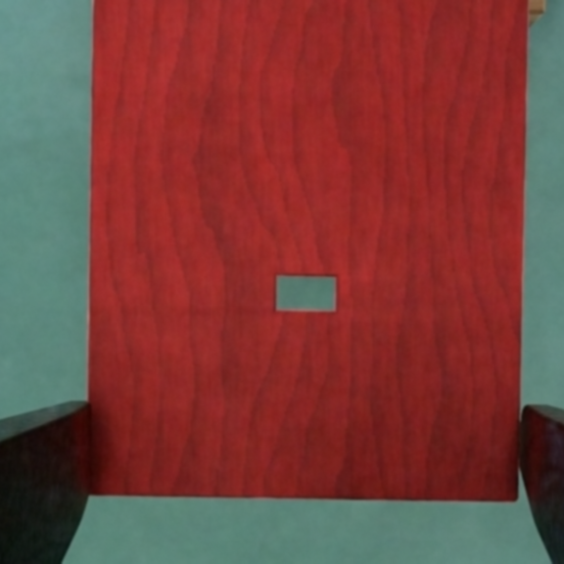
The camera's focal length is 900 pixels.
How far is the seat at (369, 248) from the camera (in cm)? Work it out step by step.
True size ≈ 6.9 cm
Opposite edges: (89, 244), (523, 251)
Apparent size = √((523 − 89)² + (251 − 244)²) = 434 px
Distance from the camera = focal length × true size / apparent size = 900 × 6.9 / 434 = 14.3 cm
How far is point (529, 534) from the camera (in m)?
0.26
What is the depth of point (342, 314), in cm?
14.4
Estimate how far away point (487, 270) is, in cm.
14.4
